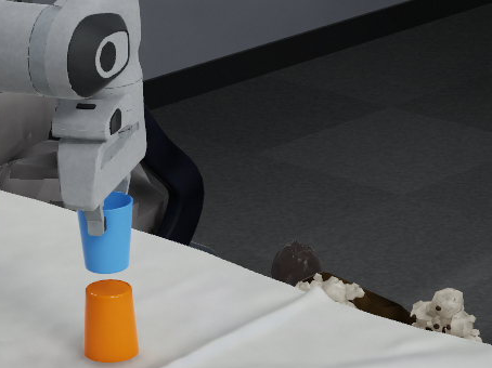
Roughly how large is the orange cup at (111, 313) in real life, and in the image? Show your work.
Physical size ≈ 9.6 cm
Opposite edges: (111, 279), (111, 362)
Size in the image = 362 − 279 = 83 px
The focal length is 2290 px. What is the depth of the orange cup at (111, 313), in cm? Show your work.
Distance from the camera = focal length × physical size ÷ size in the image = 2290 × 9.6 ÷ 83 = 264.9 cm
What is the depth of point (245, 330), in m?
2.639
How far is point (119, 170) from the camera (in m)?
2.507
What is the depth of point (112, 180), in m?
2.483
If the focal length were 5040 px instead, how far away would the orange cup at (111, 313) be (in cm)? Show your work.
Distance from the camera = focal length × physical size ÷ size in the image = 5040 × 9.6 ÷ 83 = 582.9 cm
